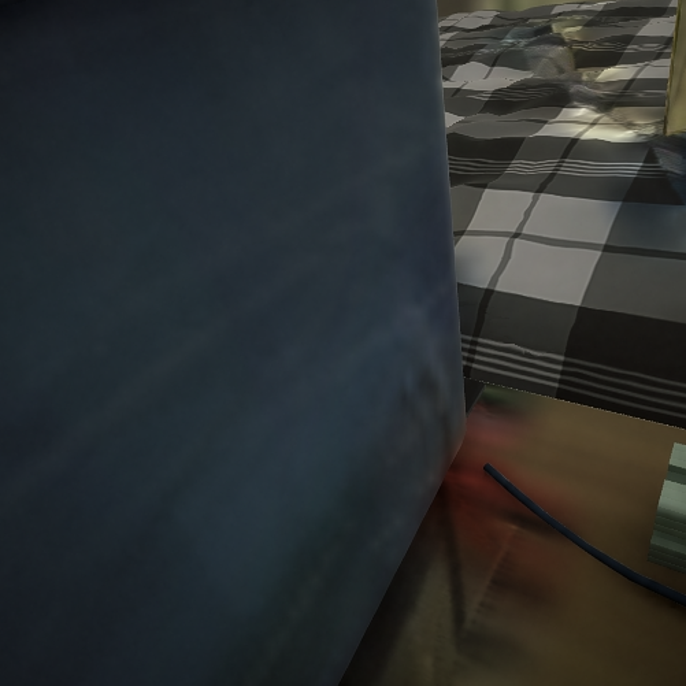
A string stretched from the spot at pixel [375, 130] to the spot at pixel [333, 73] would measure 1.0 in.
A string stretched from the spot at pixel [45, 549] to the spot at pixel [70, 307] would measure 1.6 in.
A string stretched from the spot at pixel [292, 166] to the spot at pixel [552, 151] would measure 27.6 in.
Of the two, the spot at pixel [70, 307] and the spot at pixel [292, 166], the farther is the spot at pixel [292, 166].
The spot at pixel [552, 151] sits 29.5 in from the camera.
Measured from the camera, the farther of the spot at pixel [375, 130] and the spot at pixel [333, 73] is the spot at pixel [375, 130].
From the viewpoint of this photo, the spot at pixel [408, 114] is 7.2 in away.
